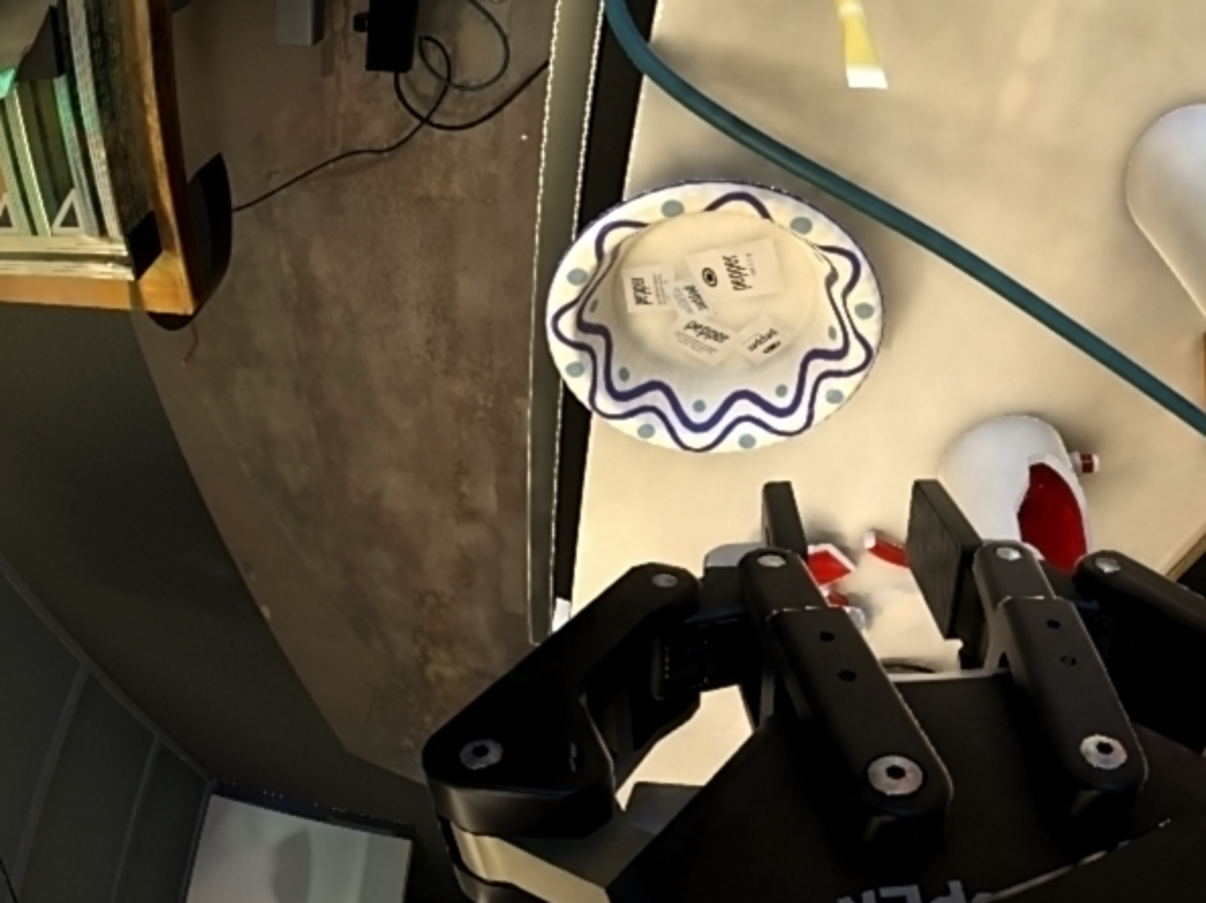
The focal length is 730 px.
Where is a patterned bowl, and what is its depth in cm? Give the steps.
Location: (606, 380)
Endpoints: (546, 315), (883, 315)
Size in pixels = 883 - 546 = 337 px
True size ≈ 14.6 cm
Distance = focal length * true size / size in pixels = 730 * 14.6 / 337 = 31.6 cm
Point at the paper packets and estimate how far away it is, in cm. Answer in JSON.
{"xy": [719, 283], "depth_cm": 32.8}
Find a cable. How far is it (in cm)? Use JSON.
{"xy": [738, 132], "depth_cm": 24.1}
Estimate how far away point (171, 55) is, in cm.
33.2
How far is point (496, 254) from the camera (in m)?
1.269
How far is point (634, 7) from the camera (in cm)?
27.9
